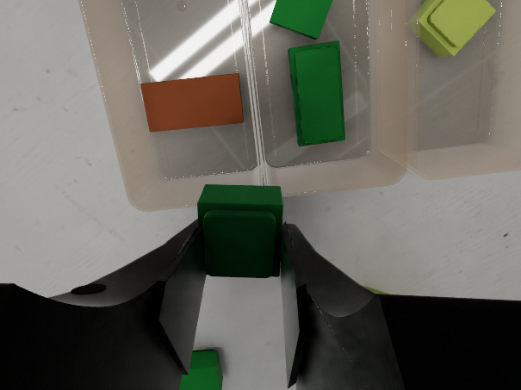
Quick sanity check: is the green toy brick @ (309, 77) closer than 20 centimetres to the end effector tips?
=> Yes.
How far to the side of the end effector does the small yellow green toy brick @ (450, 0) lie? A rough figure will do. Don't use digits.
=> Right eleven centimetres.
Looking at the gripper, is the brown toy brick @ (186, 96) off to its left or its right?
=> Left.
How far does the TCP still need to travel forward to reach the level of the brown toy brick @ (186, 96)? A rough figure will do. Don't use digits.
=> Eleven centimetres.
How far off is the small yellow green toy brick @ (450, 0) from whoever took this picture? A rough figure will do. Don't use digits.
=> Twenty centimetres.
